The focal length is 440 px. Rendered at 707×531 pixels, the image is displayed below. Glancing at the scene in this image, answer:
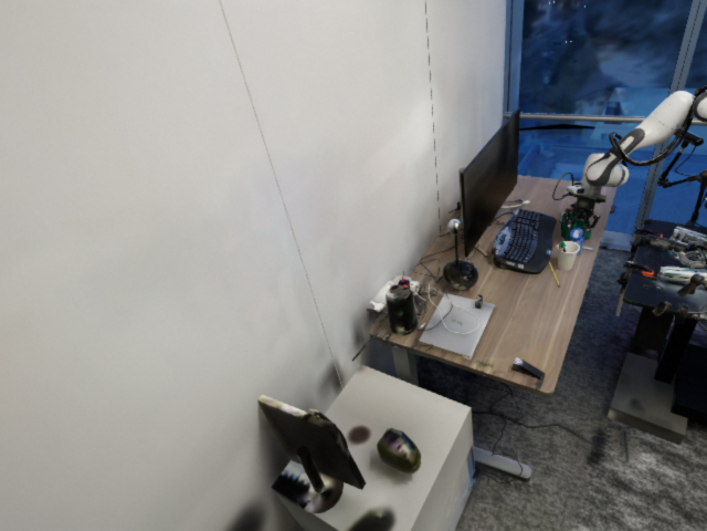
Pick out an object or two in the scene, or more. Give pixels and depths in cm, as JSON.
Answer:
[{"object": "white paper cup", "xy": [565, 262], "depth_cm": 195.1}, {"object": "silver laptop", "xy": [441, 336], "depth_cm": 178.1}, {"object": "large black monitor", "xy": [488, 197], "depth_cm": 209.4}, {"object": "black desk stand", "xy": [465, 280], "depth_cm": 193.1}, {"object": "black keyboard", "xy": [533, 238], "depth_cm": 213.4}]

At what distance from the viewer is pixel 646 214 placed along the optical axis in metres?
2.869

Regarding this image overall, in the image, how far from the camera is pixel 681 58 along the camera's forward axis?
7.583 ft

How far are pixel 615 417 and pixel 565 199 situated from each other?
1.127 metres

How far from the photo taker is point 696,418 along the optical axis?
2.000 metres

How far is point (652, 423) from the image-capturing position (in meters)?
2.038

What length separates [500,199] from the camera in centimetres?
226.3

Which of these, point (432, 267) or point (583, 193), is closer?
point (583, 193)

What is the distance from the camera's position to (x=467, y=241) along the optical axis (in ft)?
6.509

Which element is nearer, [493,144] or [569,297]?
[569,297]

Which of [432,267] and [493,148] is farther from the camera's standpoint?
[432,267]

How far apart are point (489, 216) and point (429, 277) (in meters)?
0.431

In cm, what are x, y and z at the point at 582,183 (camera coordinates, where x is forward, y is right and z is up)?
(190.8, 98.3, 35.3)

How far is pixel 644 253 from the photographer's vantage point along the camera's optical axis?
6.264ft

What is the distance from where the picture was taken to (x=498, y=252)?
2.078m

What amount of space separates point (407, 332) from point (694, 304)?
3.509 feet

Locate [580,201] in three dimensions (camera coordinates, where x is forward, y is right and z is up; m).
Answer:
(1.929, 0.984, 0.275)

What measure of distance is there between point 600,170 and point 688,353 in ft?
3.760
